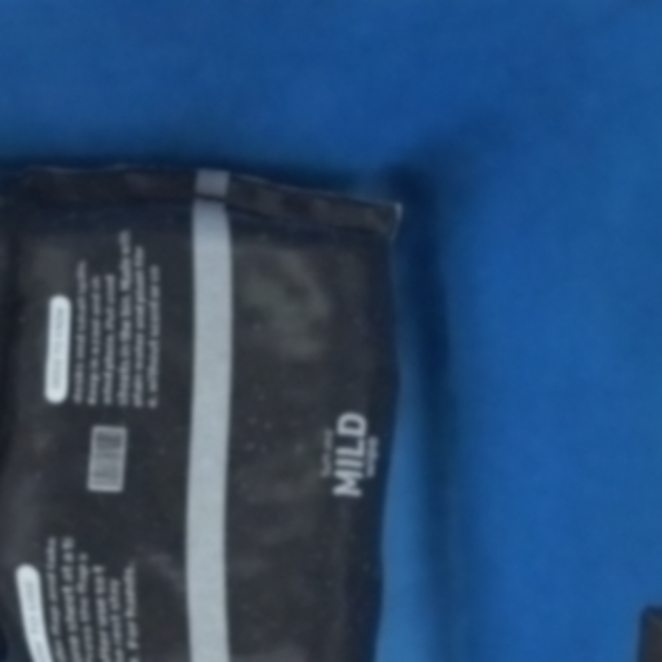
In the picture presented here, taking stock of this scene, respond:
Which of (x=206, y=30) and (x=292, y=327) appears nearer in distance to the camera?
(x=206, y=30)

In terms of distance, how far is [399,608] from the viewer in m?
0.185

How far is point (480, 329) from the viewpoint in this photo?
6.85 inches

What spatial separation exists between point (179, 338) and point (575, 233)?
0.076 m

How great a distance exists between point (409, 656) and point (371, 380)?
7.3 cm

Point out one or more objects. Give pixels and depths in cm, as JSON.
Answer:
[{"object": "black packet", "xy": [225, 522], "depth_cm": 14.6}]

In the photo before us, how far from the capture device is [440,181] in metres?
0.185

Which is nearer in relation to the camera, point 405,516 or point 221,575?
point 221,575

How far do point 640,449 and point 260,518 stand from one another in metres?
0.068

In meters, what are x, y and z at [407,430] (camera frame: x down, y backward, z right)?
(0.024, -0.187, 0.018)

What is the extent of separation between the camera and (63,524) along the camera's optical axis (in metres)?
0.140

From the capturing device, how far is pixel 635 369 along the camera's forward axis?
131mm

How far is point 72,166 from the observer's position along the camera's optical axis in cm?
17.4

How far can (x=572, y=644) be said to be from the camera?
0.487ft

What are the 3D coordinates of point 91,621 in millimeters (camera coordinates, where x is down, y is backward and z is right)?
(55, -137, -45)

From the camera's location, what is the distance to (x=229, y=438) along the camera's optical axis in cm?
14.7

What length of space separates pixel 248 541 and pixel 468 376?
0.065 metres

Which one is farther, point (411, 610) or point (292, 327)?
point (411, 610)
